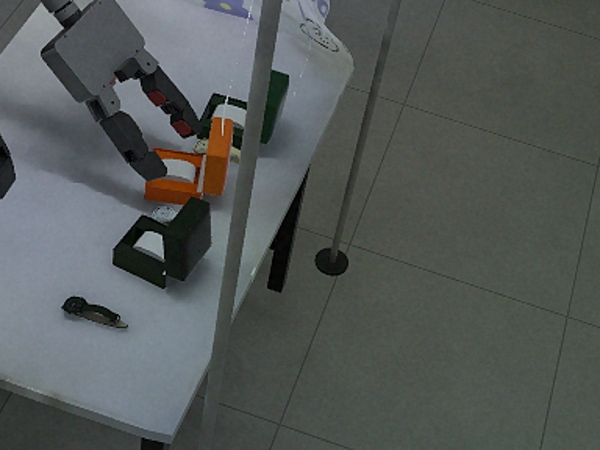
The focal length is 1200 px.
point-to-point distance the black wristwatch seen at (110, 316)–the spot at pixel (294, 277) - 114 centimetres.
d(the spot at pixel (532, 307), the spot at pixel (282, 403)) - 75 centimetres.
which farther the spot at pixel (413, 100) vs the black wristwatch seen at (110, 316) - The spot at pixel (413, 100).
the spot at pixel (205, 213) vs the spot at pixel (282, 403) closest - The spot at pixel (205, 213).
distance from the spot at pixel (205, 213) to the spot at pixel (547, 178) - 170 centimetres.
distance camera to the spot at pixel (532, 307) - 313 centimetres.
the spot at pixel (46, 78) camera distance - 237 centimetres.
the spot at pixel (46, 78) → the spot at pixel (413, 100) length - 149 centimetres.
